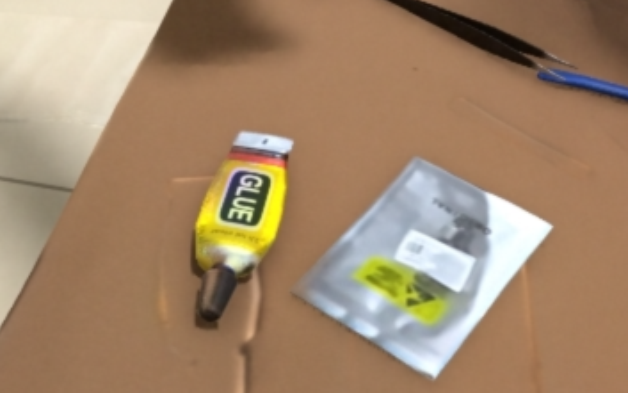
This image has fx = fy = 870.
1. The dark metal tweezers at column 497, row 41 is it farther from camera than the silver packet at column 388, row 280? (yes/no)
Yes.
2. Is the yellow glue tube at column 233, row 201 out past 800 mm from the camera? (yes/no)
No.
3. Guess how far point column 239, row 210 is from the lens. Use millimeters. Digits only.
355
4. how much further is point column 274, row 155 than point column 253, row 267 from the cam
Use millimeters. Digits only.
55
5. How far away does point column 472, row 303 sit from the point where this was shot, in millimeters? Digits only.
341
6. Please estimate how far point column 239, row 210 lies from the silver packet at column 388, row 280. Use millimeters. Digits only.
66
